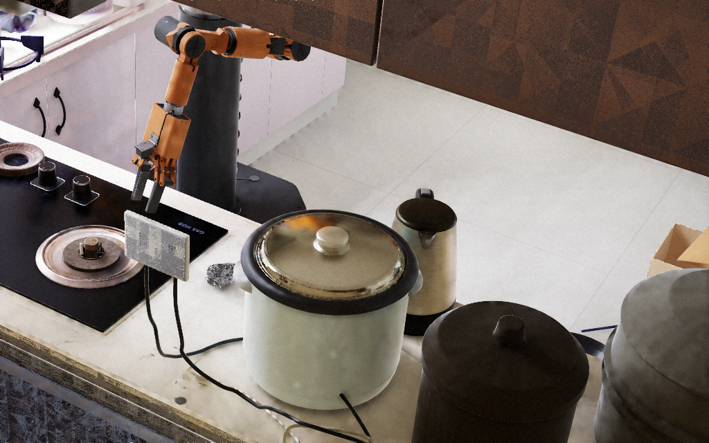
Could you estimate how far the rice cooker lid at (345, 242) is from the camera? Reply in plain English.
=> The range from the camera to the rice cooker lid at (345, 242) is 2.08 m.
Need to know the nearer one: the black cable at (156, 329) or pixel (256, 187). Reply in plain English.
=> Of the black cable at (156, 329) and pixel (256, 187), the lower depth value goes to the black cable at (156, 329).
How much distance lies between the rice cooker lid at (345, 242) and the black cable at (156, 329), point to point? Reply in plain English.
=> The real-world distance between the rice cooker lid at (345, 242) and the black cable at (156, 329) is approximately 0.35 m.
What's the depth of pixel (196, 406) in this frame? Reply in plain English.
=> The camera's distance to pixel (196, 406) comes out to 2.12 m.
